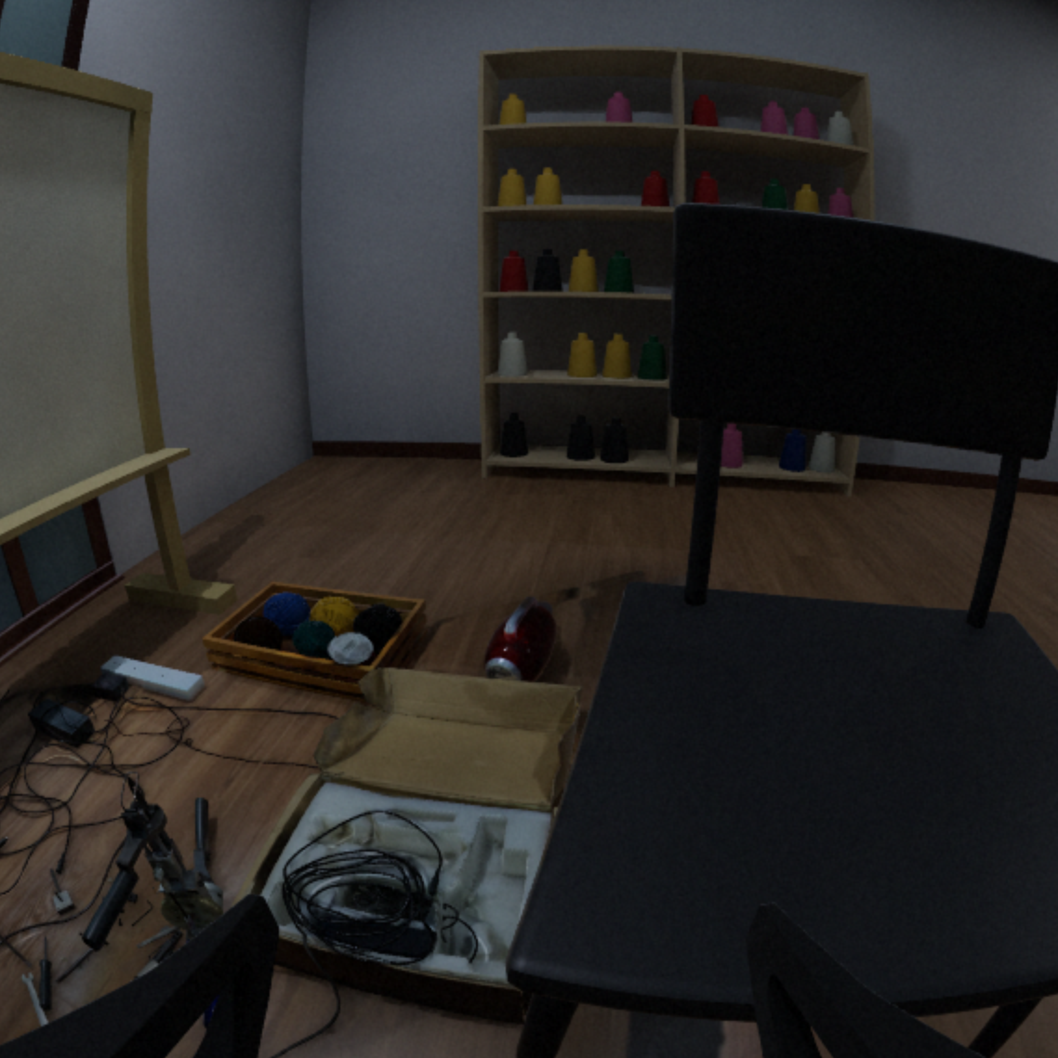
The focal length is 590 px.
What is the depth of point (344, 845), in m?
0.69
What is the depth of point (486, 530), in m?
2.00
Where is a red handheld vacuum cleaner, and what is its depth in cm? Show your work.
Position in the image: (534, 620)
Edge pixels: (495, 632), (551, 651)
Size in pixels = √((551 − 495)² + (651 − 632)²) = 59 px
Real size ≈ 11.9 cm
Distance = focal length × real size ÷ size in pixels = 590 × 11.9 ÷ 59 = 119.0 cm
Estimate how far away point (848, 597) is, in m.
1.51
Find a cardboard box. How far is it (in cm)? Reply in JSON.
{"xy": [515, 759], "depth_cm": 90.8}
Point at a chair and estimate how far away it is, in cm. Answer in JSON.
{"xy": [884, 724], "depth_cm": 36.1}
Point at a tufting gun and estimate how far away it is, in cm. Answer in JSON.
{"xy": [188, 902], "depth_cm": 51.4}
